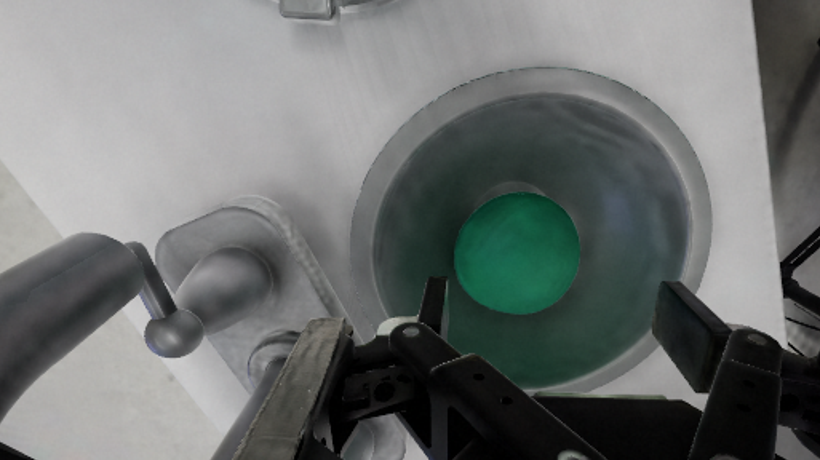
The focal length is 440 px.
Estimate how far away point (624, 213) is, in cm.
23.7
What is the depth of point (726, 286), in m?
0.21
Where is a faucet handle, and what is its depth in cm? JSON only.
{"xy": [229, 297], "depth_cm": 16.2}
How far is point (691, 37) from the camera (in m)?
0.17
